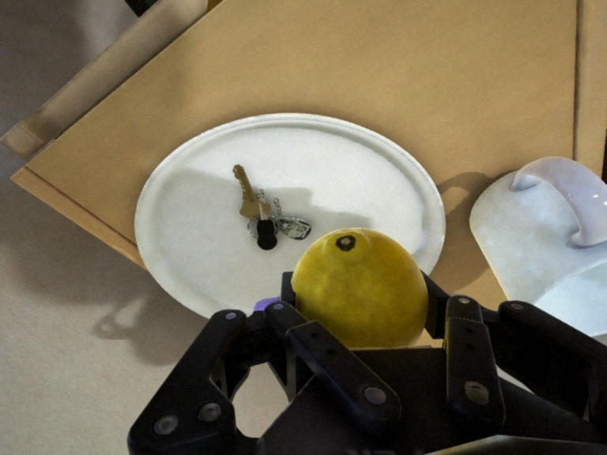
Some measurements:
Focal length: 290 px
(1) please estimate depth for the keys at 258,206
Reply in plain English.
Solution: Roughly 23.5 cm.
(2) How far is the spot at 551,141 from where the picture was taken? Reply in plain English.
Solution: It's roughly 21.6 cm from the lens.
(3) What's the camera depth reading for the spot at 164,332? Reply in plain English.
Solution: Looks like 39.7 cm.
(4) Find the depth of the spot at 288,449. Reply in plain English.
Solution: Roughly 6.5 cm.
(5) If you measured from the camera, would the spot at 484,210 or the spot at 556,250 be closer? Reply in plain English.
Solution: Closer: the spot at 556,250
